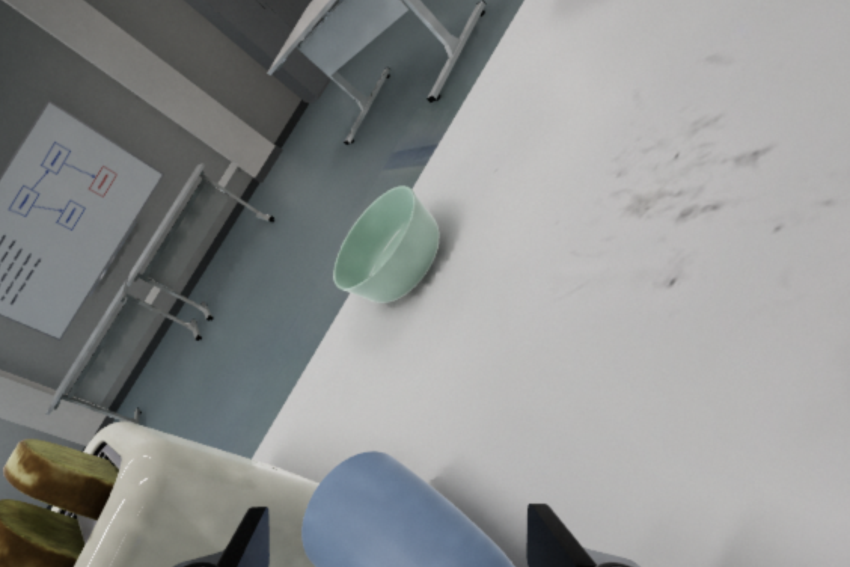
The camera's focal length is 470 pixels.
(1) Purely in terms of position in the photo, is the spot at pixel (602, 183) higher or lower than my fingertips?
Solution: higher
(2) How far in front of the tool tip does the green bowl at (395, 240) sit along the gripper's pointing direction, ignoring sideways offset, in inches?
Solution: 13.5 in
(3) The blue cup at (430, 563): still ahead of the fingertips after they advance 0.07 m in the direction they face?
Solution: no
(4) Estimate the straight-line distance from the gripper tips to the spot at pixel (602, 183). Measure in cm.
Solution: 26.7 cm
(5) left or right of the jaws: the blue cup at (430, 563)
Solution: right
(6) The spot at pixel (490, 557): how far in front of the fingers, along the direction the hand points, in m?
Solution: 0.039 m
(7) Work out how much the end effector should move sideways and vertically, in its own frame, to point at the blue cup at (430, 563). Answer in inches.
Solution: right: 0.7 in, then down: 1.5 in
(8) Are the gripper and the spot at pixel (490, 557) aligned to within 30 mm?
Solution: no
